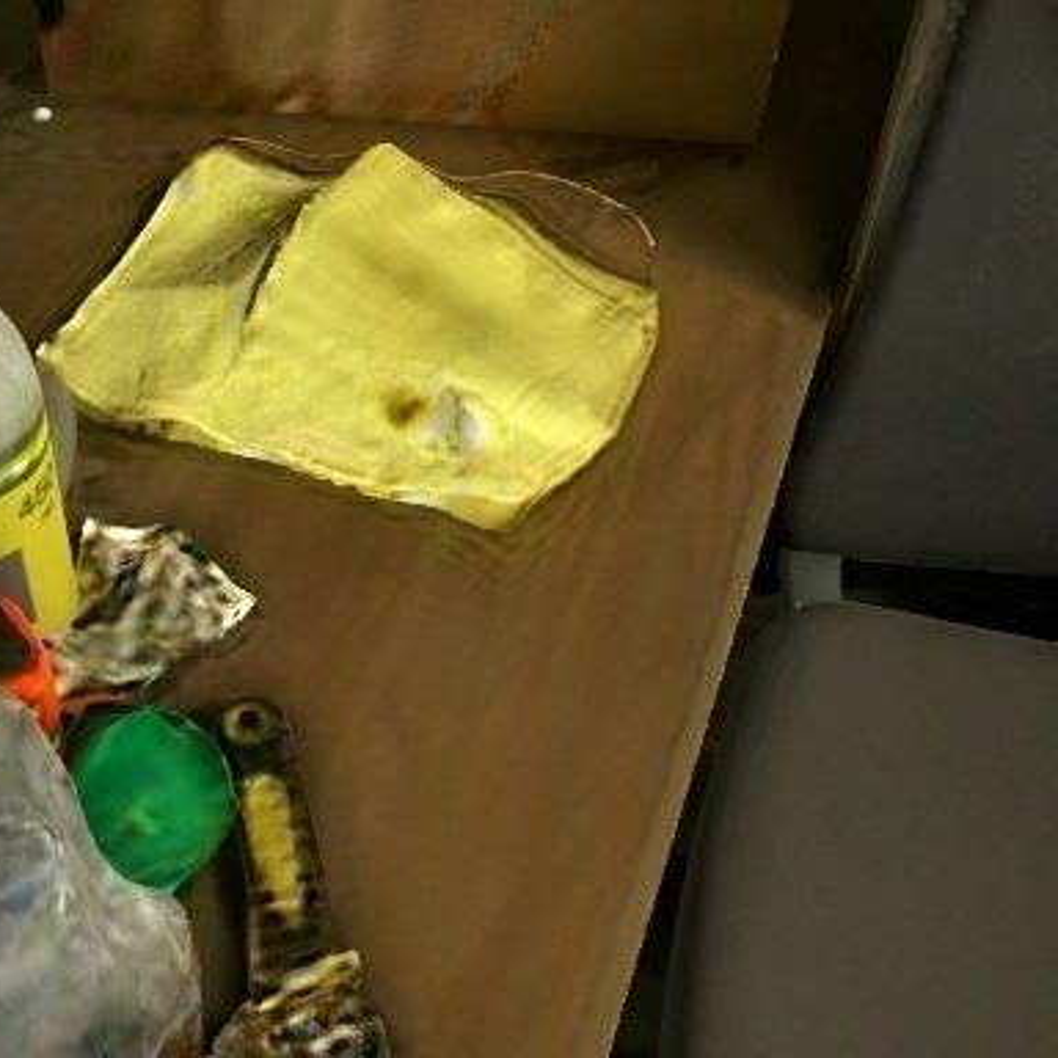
The yellow cloth at pixel 332,376 length, in mm? Leave out the unit. -> 225
What is the Euclidean distance between the crumpled wrapper at pixel 161,585 and the yellow cloth at pixel 332,376, in mm? Leave out the unit. -> 119
